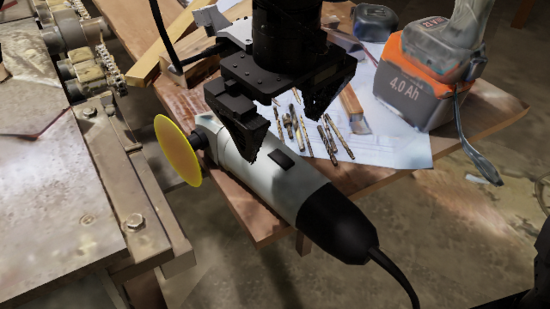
The tape measure at (362, 15) to the spot at pixel (456, 233), how far in inches?

Around 43 inches, point to point.

distance from camera to the light wooden plank at (147, 73) in inches?

That's 25 inches.

Depth estimate for the tape measure at (362, 15), please. I need it in inches.

About 29 inches.

What's the z-distance of the grey angle grinder at (326, 209) from the camera in inches?

The grey angle grinder at (326, 209) sits about 17 inches away.

Estimate the camera's range to the spot at pixel (456, 233). I need it in inches.

That's 60 inches.

which one closer to camera, the spot at pixel (178, 118) or the spot at pixel (481, 261)?

I'd say the spot at pixel (178, 118).

Give me the range from the camera to the spot at pixel (312, 245). I need it in inches.

Roughly 58 inches from the viewpoint.

